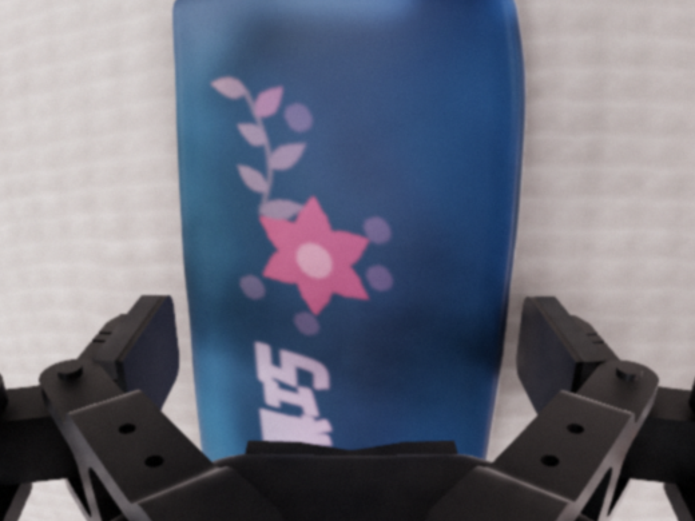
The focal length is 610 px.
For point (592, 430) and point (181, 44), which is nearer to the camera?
point (592, 430)

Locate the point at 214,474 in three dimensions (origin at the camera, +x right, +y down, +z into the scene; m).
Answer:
(-0.015, 0.025, 0.067)

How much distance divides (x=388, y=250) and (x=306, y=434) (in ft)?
0.187

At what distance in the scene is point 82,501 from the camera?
96 millimetres

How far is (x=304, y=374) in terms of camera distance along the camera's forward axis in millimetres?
154

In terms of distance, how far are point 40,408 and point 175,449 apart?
4.1 centimetres

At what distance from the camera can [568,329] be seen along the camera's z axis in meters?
0.124

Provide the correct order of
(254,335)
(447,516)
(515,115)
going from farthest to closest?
(254,335), (515,115), (447,516)

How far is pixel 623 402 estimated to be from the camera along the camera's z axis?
0.093 m

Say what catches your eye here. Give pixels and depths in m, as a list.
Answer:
- dark blue case [398,302]: 0.143 m

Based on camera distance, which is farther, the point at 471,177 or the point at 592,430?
the point at 471,177

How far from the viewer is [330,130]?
5.21 inches

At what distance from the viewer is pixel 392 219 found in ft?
0.447

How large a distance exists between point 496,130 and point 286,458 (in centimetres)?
8.0

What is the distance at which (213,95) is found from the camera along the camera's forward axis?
0.135m

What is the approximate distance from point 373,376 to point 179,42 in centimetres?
9.3

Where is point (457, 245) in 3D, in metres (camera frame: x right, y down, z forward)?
(0.025, -0.003, 0.135)

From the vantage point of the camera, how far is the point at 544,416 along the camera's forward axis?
82mm
